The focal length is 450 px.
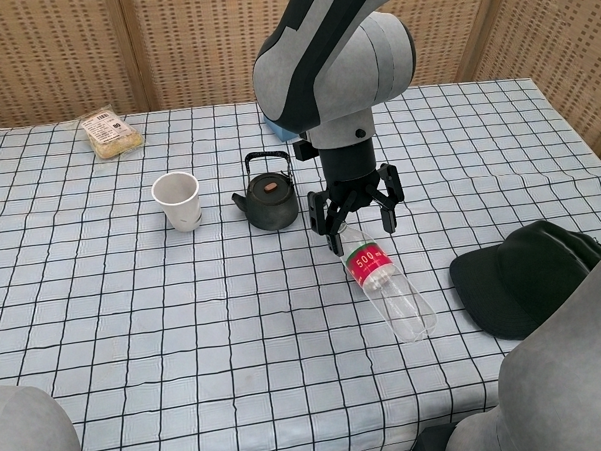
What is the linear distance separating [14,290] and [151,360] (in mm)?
258

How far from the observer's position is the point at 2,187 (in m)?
0.842

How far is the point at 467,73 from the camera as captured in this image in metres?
1.463

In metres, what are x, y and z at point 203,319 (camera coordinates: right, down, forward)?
(-0.145, 0.139, 0.676)

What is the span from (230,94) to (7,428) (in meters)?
1.195

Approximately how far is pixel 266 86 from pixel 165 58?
0.859 meters

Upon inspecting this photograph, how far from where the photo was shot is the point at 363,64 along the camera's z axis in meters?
0.456

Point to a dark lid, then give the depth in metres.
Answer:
[277, 186], 0.771 metres

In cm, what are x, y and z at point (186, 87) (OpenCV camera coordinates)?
(-31.8, -38.5, 126.5)

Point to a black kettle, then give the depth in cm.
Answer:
(256, 212), 76.3 cm

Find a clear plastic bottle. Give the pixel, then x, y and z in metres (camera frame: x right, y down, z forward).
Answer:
(417,317), at (0.157, 0.123, 0.610)

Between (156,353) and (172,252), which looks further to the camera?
(172,252)

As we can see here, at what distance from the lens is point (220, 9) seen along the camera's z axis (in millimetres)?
1124

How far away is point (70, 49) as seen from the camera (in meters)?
1.134

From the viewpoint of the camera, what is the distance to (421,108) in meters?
1.012

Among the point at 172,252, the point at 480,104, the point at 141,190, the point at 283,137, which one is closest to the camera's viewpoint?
the point at 172,252

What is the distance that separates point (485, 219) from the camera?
2.650 ft

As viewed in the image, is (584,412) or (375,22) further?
(375,22)

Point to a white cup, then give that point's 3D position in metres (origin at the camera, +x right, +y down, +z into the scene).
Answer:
(185,196), at (-0.200, -0.050, 0.788)

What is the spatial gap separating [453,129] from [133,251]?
0.684 m

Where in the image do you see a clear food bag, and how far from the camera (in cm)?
(109,143), 87.4 cm

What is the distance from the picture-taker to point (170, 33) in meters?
1.144
